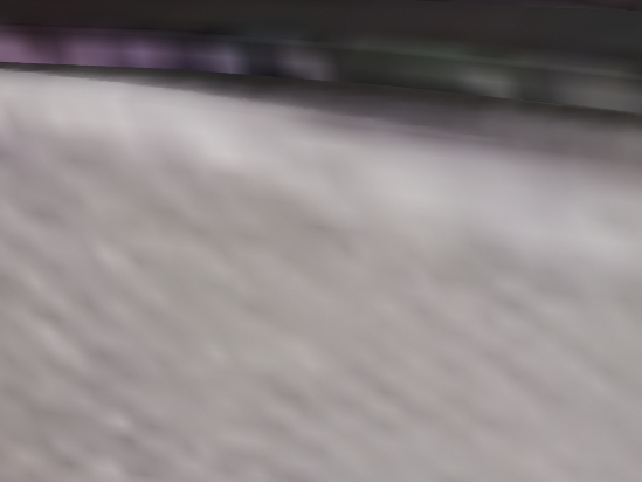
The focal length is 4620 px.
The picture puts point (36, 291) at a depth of 86.9 centimetres.
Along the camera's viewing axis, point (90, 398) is 87.3 centimetres out.
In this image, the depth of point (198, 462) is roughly 86.6 centimetres.
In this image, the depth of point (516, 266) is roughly 81.8 centimetres.
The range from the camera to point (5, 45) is 85.6 centimetres.
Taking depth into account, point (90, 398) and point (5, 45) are 7.0 centimetres apart.
